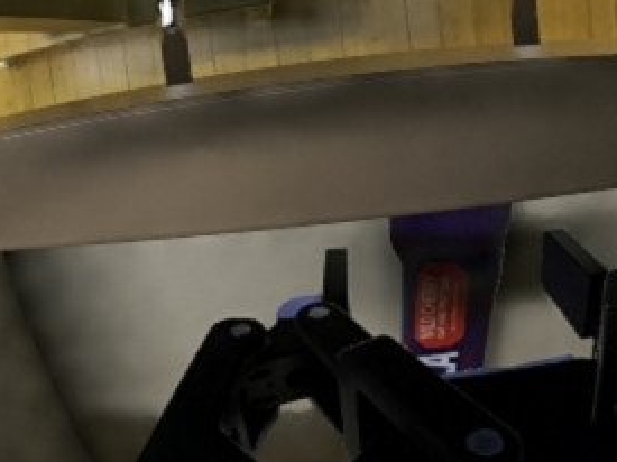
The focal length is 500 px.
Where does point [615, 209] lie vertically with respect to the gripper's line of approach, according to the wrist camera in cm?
Shift 0.7 cm up to line up.
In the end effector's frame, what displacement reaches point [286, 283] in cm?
It's 5.8 cm to the left, 2.4 cm down and 2.7 cm forward.
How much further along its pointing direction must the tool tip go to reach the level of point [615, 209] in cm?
2.5 cm from the fingertips.
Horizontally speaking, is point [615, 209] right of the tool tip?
Yes
